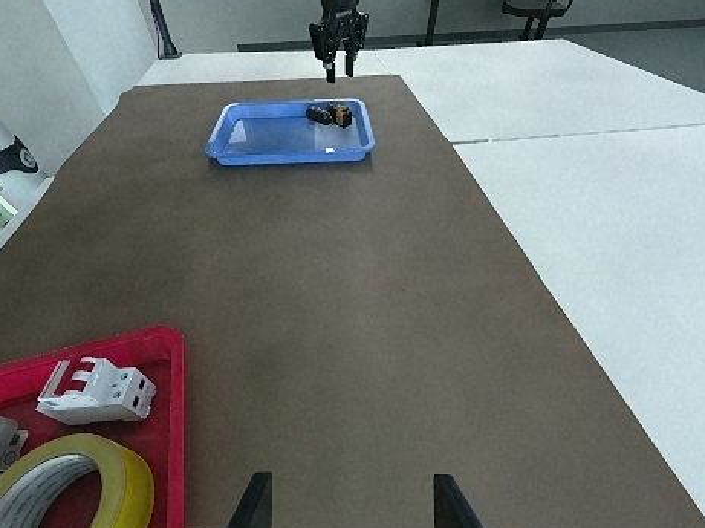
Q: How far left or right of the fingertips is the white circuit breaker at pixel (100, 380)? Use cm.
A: About 22.2 centimetres left, I think.
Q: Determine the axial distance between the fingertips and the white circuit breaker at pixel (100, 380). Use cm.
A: Approximately 17.3 centimetres.
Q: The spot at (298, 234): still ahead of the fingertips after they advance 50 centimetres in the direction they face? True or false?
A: false
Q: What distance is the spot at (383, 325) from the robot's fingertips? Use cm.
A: The spot at (383, 325) is 28.8 centimetres away.
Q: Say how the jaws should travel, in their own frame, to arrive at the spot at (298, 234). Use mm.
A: Move the gripper 72 millimetres left, 173 millimetres up and 387 millimetres forward.
